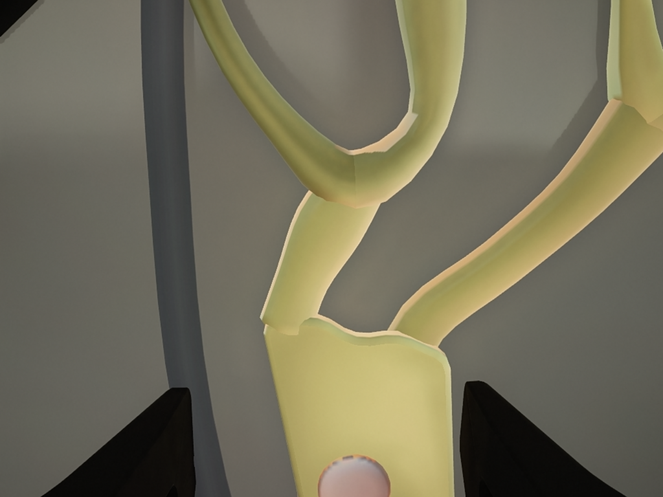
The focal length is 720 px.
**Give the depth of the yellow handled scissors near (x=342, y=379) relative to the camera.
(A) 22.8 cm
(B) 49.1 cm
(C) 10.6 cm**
C

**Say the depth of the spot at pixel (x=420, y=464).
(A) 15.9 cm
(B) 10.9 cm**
B

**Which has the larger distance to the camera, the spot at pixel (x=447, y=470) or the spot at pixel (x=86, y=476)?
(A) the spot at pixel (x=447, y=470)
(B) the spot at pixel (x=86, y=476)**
A

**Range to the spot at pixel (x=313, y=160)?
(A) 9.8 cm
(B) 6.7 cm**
A

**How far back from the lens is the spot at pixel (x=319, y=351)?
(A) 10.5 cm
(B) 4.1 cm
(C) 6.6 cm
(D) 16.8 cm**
A

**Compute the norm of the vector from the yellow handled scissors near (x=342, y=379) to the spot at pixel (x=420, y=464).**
1.8 cm

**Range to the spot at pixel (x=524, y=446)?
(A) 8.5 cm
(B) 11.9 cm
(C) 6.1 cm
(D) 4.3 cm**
A

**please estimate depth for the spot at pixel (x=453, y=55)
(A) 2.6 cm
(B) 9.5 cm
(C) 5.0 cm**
B

